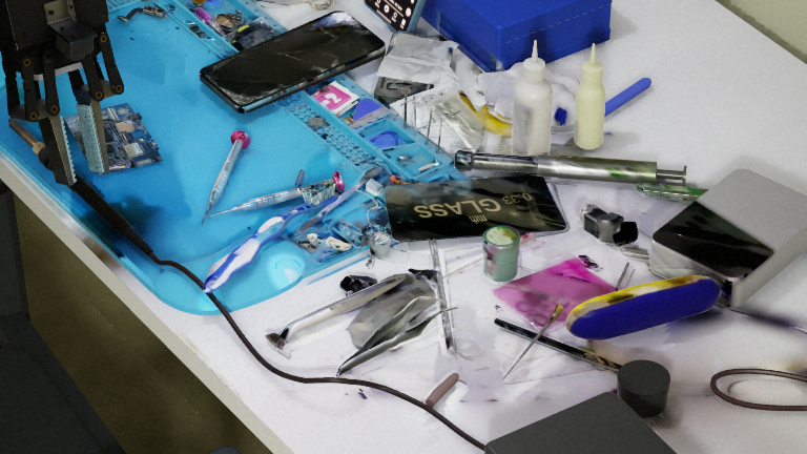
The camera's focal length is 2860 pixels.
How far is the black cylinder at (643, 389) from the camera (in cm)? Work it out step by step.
True size ~ 4.8 cm
Edges: (643, 359), (643, 418)
Apparent size = 418 - 359 = 59 px
Distance from the camera = focal length * true size / apparent size = 2860 * 4.8 / 59 = 232.7 cm
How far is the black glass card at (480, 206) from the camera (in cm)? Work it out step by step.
True size ~ 14.7 cm
Edges: (387, 214), (555, 201)
Apparent size = sqrt((555 - 387)**2 + (214 - 201)**2) = 169 px
Distance from the camera = focal length * true size / apparent size = 2860 * 14.7 / 169 = 248.8 cm
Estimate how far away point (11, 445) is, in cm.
265.8
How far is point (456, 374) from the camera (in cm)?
228.2
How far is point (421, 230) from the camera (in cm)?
242.1
